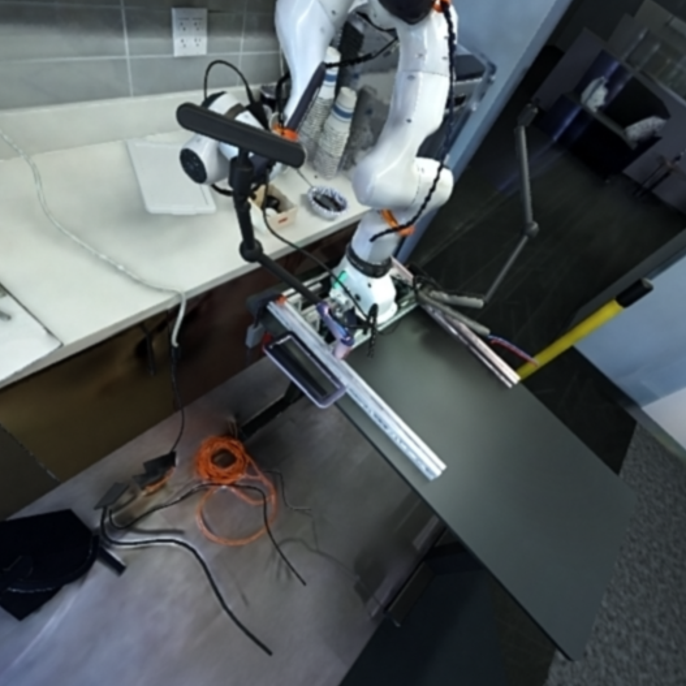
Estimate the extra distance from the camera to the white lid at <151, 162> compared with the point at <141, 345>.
0.18 metres
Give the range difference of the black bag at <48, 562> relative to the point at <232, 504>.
-0.43 metres
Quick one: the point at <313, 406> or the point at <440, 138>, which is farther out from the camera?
the point at <313, 406>
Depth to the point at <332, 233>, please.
1.46 metres
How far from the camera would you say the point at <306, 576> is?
1.43 metres
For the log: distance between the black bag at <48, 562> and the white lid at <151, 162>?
1.29 metres
